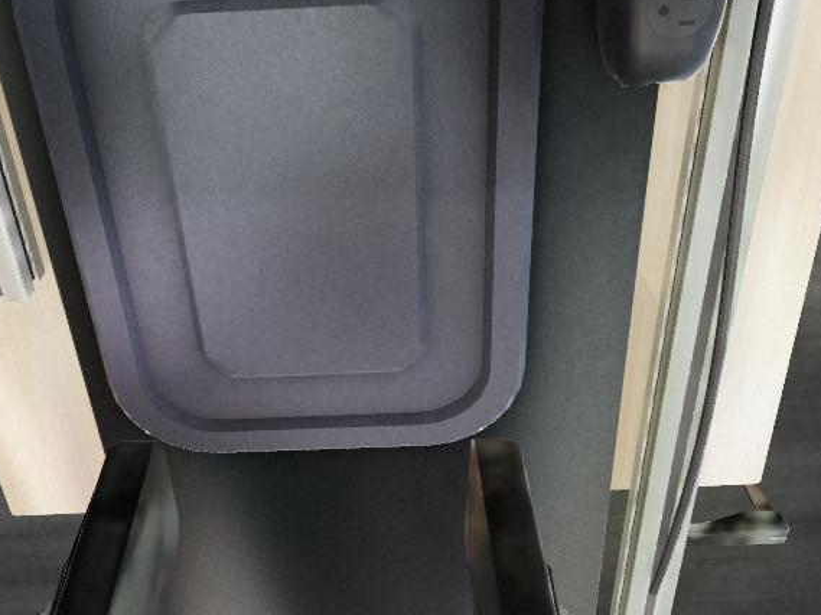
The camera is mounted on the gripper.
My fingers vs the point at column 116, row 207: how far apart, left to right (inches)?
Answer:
5.9 inches to the left
